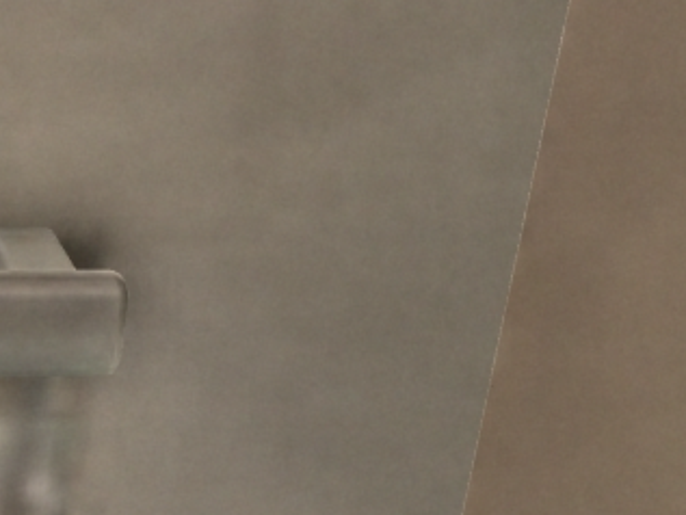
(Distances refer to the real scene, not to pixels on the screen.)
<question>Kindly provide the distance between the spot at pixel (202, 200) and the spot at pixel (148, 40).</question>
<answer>22 mm</answer>
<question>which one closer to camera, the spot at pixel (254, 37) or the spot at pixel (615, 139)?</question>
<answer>the spot at pixel (615, 139)</answer>
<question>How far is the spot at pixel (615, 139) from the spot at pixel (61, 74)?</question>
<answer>91 mm</answer>
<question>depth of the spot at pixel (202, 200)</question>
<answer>222 mm</answer>
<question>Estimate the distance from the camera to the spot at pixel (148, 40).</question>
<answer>211 mm</answer>
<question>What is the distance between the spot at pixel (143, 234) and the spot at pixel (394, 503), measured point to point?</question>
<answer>57 mm</answer>
